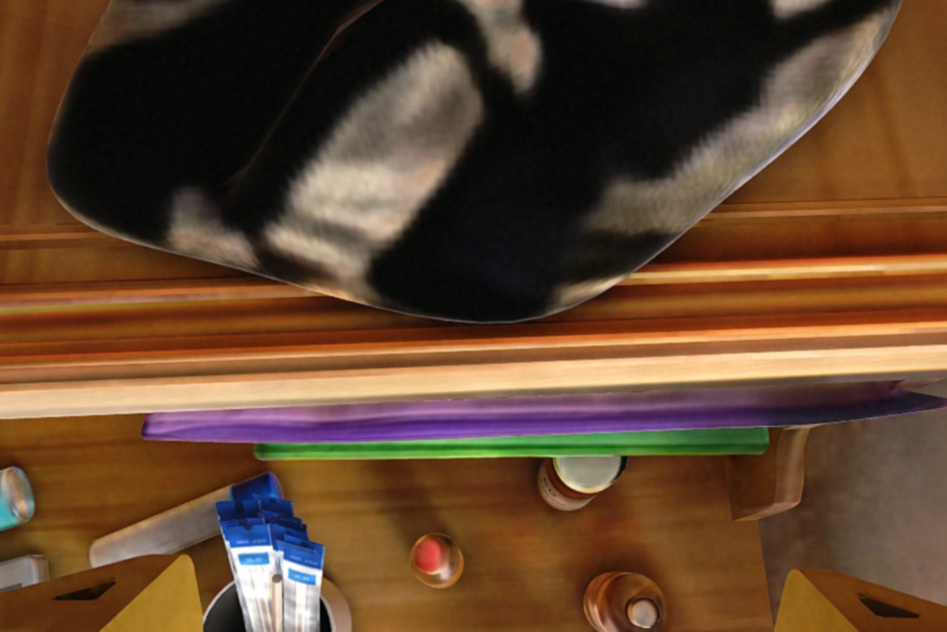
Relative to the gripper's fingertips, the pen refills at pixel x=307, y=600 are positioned 108 mm to the left, 254 mm down and 241 mm forward.
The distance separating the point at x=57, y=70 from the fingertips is 124 mm.
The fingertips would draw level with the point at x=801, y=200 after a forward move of 59 mm.
